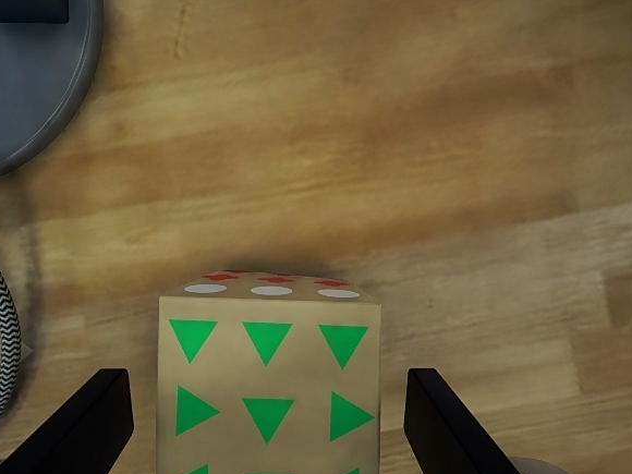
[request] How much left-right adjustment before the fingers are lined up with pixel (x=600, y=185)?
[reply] 0.143m right
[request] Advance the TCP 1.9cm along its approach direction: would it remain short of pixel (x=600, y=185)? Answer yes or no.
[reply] Yes
